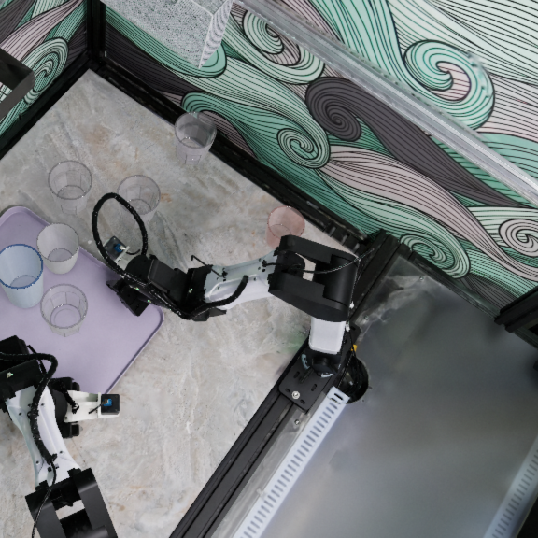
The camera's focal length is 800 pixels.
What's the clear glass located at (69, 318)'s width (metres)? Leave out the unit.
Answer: 0.08
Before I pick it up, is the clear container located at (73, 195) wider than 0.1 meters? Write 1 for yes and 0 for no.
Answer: 0
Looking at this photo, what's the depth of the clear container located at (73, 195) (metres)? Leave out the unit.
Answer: 1.58
